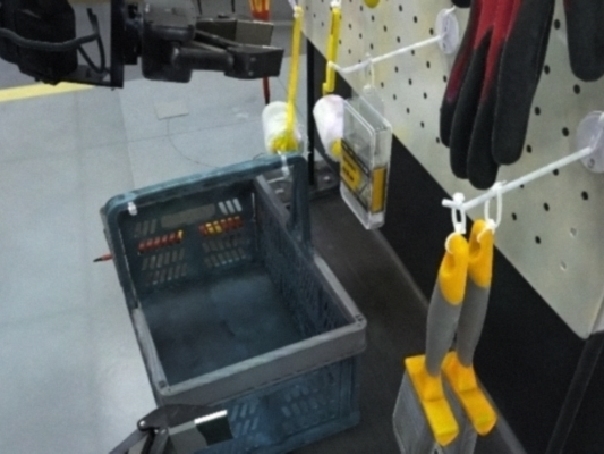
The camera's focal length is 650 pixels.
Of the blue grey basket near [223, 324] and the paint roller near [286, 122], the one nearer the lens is the paint roller.
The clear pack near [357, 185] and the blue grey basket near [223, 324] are 33.4 cm apart.
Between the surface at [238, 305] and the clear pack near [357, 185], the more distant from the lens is the surface at [238, 305].
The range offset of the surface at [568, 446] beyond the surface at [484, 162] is 27.5 cm.
